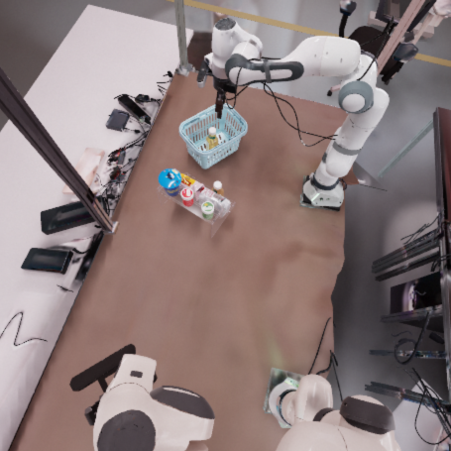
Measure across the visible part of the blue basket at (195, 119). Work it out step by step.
Physical size ~ 33.2 cm
Edge pixels: (187, 149), (240, 117)
Apparent size = sqrt((240 - 187)**2 + (149 - 117)**2) = 62 px
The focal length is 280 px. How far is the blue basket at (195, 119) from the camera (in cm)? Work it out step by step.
Depth = focal length * physical size / apparent size = 280 * 33.2 / 62 = 149.9 cm
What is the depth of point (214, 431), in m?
1.127
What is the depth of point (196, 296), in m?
1.312
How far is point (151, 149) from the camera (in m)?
1.585
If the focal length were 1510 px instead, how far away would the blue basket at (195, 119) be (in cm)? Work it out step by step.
Depth = focal length * physical size / apparent size = 1510 * 33.2 / 62 = 808.6 cm
